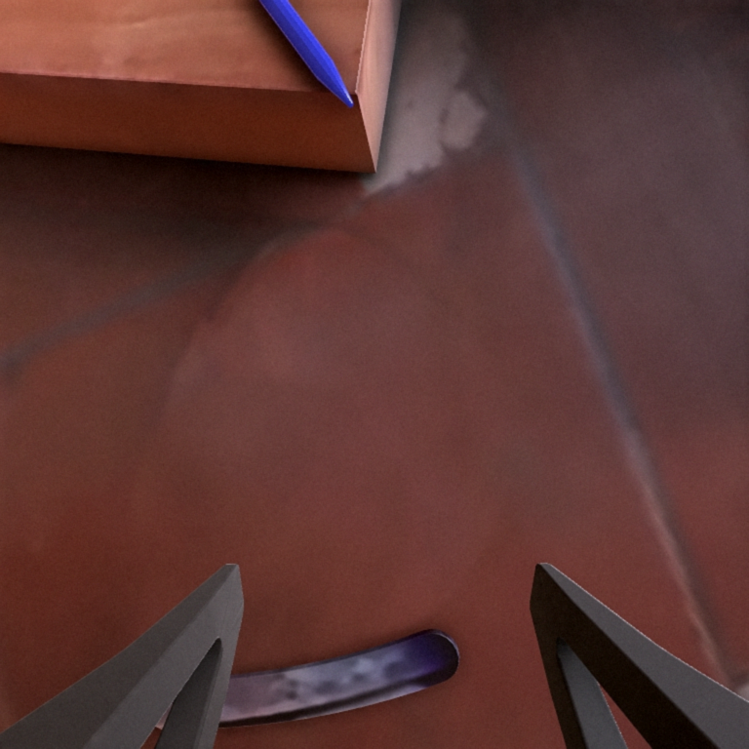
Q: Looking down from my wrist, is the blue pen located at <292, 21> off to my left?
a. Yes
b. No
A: a
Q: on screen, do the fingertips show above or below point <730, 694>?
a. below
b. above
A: b
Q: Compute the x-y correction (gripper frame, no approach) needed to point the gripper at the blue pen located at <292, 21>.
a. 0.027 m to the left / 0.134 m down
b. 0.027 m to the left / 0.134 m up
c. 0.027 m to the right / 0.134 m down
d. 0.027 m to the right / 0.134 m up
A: b
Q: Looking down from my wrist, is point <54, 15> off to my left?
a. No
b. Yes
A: b
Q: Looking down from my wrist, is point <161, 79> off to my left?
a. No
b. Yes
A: b
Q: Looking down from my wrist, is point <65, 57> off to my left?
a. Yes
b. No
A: a
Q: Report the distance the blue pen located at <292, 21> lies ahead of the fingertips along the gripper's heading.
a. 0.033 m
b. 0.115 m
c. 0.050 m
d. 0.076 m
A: d
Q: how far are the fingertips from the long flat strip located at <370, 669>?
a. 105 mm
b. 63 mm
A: a
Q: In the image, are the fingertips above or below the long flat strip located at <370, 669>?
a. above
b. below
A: a
